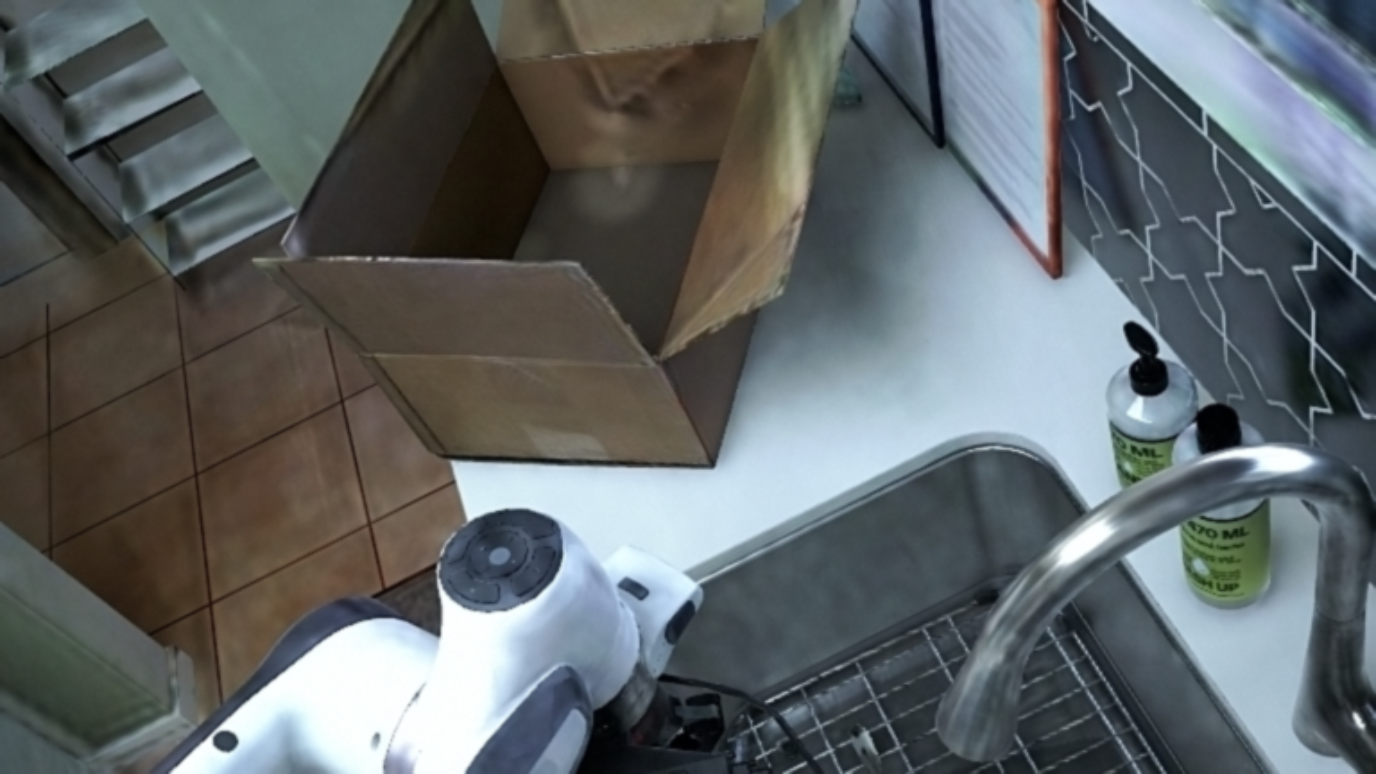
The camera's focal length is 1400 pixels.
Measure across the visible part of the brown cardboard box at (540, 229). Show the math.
Actual span ≈ 44.0 cm
Edges: (290, 224), (798, 235)
Apparent span = sqrt((798 - 290)^2 + (235 - 224)^2) = 508 px
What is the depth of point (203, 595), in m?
2.669
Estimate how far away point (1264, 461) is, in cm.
70.7
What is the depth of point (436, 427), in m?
1.363
